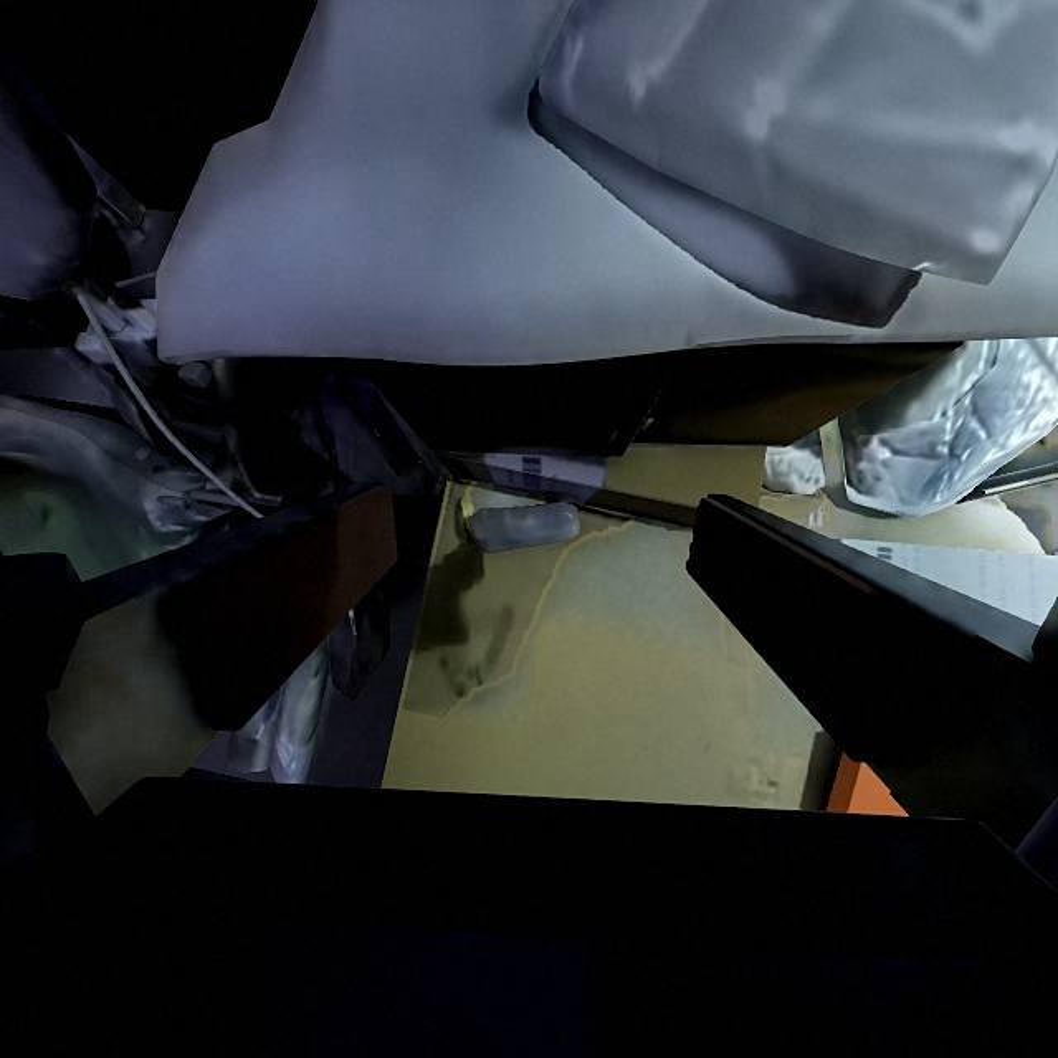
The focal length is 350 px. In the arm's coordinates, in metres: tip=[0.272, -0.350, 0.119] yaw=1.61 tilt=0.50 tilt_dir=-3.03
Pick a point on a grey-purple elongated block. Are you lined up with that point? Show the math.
Grey-purple elongated block: at (523, 526)
Going straight down, the gripper lands at: (544, 552)
Gap right in the picture ≈ -0.012 m
Gap up in the picture ≈ 0.012 m
Picture right, in the arm's axes = (cos(yaw), sin(yaw)) = (cos(1.61), sin(1.61)) = (-0.039, 0.999)
Picture up, in the arm's axes = (-sin(yaw), cos(yaw)) = (-0.999, -0.039)
Move = gap right × picture right + gap up × picture up = -0.012 × (-0.039, 0.999) + 0.012 × (-0.999, -0.039) = (-0.012, -0.012) m
New position = tip + move = (0.272, -0.350) + (-0.012, -0.012) = (0.260, -0.362) m
Length of the move = √((-0.012)² + (-0.012)²) = 0.017 m
Lined up (within 0.02 m)? 0.017 < 0.02, so yes
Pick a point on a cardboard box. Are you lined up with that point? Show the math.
Cardboard box: at (700, 470)
Going straight down, the gripper lands at: (544, 552)
Gap right in the picture ≈ 0.078 m
Gap up in the picture ≈ 0.041 m
Picture right, in the arm's axes = (cos(yaw), sin(yaw)) = (cos(1.61), sin(1.61)) = (-0.039, 0.999)
Picture up, in the arm's axes = (-sin(yaw), cos(yaw)) = (-0.999, -0.039)
Move = gap right × picture right + gap up × picture up = 0.078 × (-0.039, 0.999) + 0.041 × (-0.999, -0.039) = (-0.044, 0.076) m
New position = tip + move = (0.272, -0.350) + (-0.044, 0.076) = (0.228, -0.274) m
Length of the move = √((-0.044)² + 0.076²) = 0.088 m
Lined up (within 0.02 m)? 0.088 ≥ 0.02, so no
